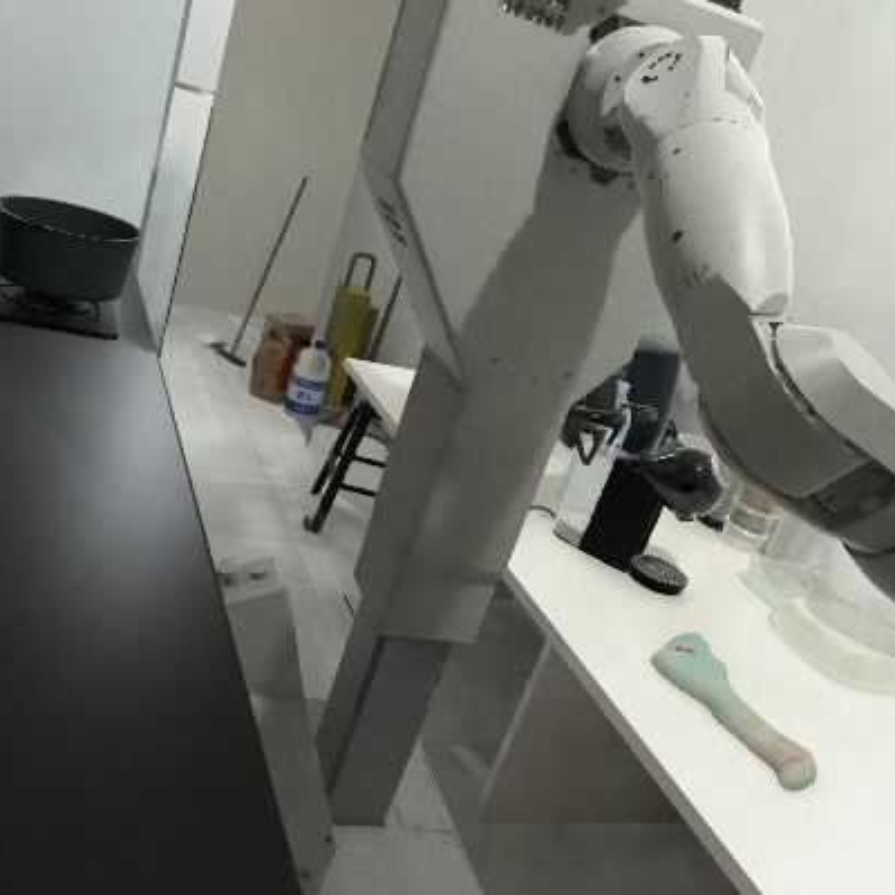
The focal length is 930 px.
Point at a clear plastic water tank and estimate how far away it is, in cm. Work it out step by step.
Position in the image: (576, 520)
Opposite edges: (562, 536), (607, 445)
Size in the image = sqrt((607 - 562)^2 + (536 - 445)^2) = 102 px
Actual size: about 19.4 cm
Depth = focal length * actual size / size in the image = 930 * 19.4 / 102 = 176.9 cm
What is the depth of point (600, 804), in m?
2.024
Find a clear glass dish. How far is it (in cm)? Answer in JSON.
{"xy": [788, 625], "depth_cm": 163.3}
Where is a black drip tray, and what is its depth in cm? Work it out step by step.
Position in the image: (656, 580)
Opposite edges: (631, 562), (684, 588)
Size in the image = sqrt((684 - 631)^2 + (588 - 562)^2) = 59 px
Actual size: about 10.1 cm
Depth = focal length * actual size / size in the image = 930 * 10.1 / 59 = 159.2 cm
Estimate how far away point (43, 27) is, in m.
1.775
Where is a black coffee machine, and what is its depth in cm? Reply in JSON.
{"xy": [634, 509], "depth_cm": 166.2}
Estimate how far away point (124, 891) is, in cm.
52.3
